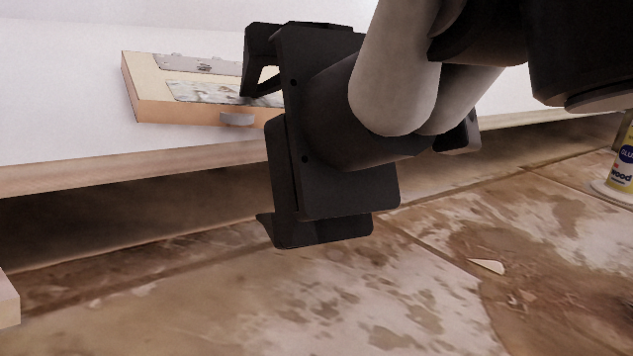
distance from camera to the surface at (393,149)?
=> 0.249m
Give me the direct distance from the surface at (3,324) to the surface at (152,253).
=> 0.099m
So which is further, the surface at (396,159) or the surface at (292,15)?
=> the surface at (292,15)
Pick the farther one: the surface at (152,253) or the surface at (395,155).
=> the surface at (152,253)
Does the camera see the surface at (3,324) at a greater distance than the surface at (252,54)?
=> no
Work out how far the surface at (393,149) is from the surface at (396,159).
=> 0.014m
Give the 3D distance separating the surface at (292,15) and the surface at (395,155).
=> 0.637m
